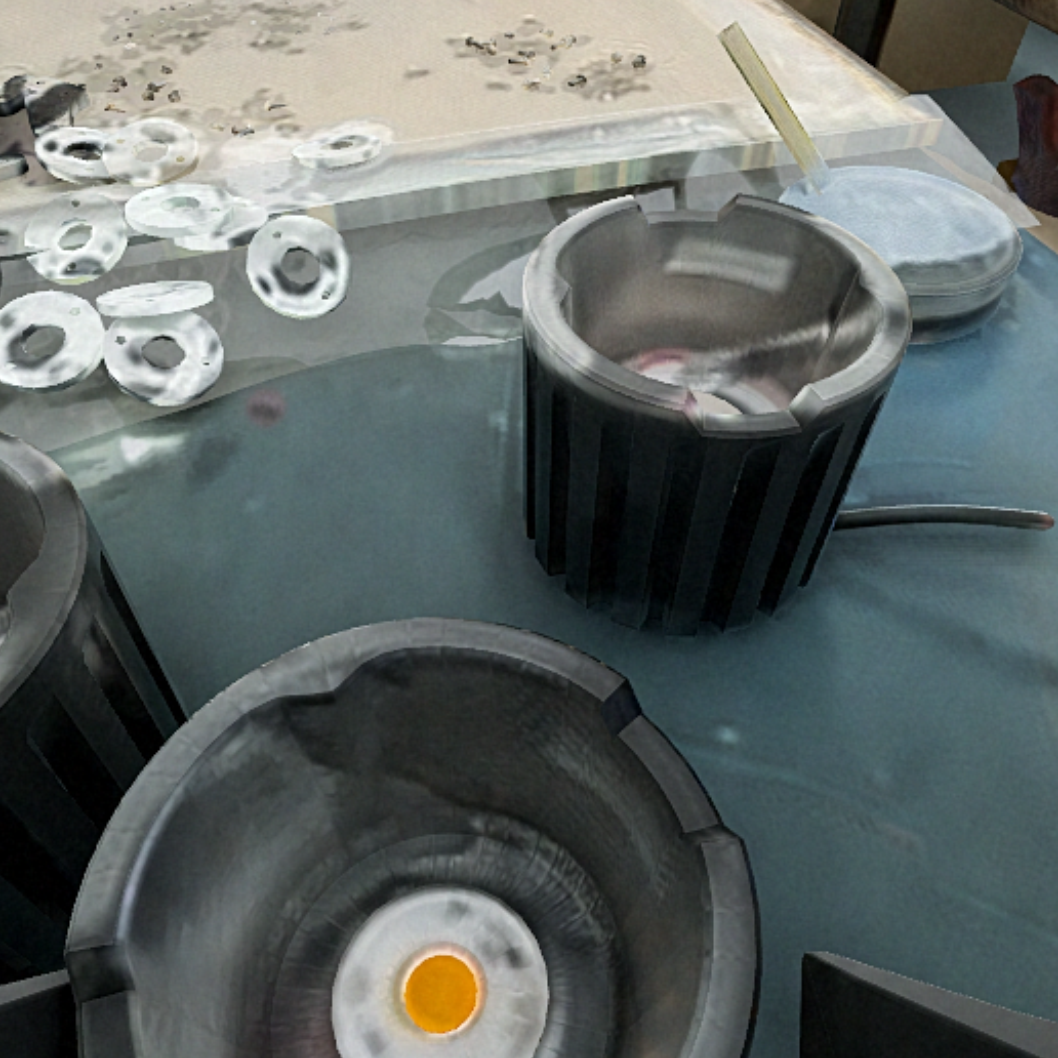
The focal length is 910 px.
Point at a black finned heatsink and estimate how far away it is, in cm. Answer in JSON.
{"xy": [505, 1044], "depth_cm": 10.2}
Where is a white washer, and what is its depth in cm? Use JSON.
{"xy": [185, 333], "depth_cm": 20.7}
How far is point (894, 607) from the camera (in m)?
0.173
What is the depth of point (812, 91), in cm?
29.3
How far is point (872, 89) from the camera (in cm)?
29.6
